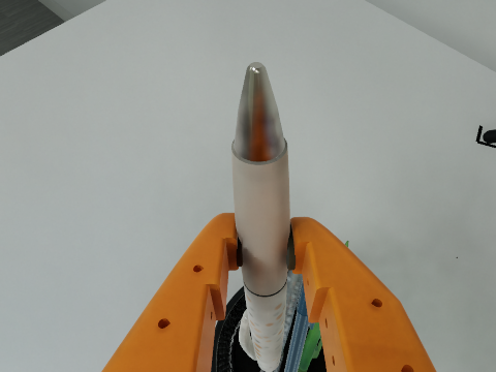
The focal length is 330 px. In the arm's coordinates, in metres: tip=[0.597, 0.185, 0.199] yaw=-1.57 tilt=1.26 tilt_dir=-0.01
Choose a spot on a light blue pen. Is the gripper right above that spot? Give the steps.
Light blue pen: at (291, 359)
Where the gripper would land: (267, 315)
Error right in the image ≈ 0.014 m
Error up in the image ≈ -0.031 m
Image right, in the arm's axes = (cos(yaw), sin(yaw)) = (cos(-1.57), sin(-1.57)) = (0.001, -1.000)
Image up, in the arm's axes = (-sin(yaw), cos(yaw)) = (1.000, 0.001)
Move = error right · image right + error up · image up = 0.014 · (0.001, -1.000) + (-0.031) · (1.000, 0.001) = (-0.031, -0.014) m
Goal = tip + move = (0.597, 0.185) + (-0.031, -0.014) = (0.566, 0.171) m
Length of the move = √((-0.031)² + (-0.014)²) = 0.034 m
Lined up (within 0.02 m)? 0.034 ≥ 0.02, so no
